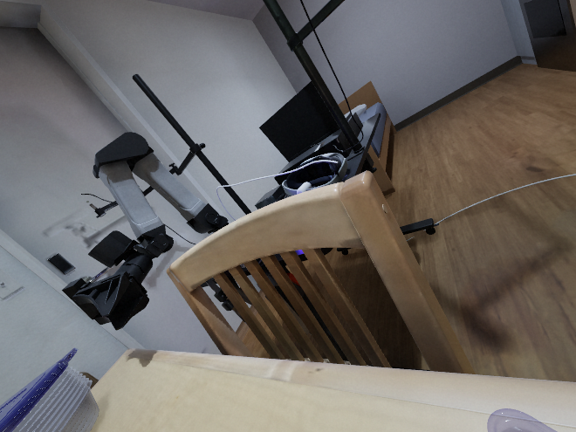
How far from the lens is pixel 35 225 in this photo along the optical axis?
1.110m

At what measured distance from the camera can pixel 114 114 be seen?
1574mm

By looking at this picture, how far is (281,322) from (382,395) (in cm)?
149.4

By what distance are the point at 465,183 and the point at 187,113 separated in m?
2.164

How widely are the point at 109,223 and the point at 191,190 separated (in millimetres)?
571

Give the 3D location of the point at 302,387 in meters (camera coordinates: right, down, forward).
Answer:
(0.012, 0.145, 0.190)

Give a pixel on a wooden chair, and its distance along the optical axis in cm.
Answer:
(341, 223), 24.2 cm

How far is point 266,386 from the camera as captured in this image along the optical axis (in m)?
0.211

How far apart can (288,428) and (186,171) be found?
1.767m

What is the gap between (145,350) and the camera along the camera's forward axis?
1.518 feet

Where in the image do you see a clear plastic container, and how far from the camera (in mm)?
[30,414], 268 mm

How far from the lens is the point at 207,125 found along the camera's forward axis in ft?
6.627

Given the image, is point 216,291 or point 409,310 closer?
point 409,310

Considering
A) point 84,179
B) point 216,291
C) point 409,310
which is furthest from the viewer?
point 84,179

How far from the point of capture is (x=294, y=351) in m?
0.450

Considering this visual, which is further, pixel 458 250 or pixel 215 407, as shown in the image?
pixel 458 250

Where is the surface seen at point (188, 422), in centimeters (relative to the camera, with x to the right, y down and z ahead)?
(-10.4, 21.7, 23.0)

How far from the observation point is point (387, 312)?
111.0 centimetres

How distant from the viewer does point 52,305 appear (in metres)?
0.965
